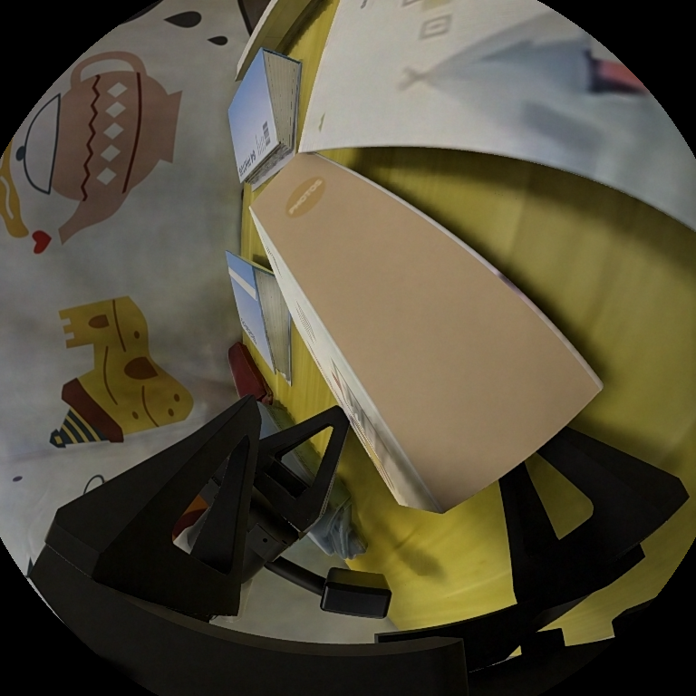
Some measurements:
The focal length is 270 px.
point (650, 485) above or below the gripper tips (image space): below
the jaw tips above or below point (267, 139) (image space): below
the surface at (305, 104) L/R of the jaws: left
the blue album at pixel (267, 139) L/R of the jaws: left
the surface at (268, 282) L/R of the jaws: left
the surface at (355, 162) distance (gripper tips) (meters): 0.145
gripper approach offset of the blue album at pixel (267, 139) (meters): 0.206
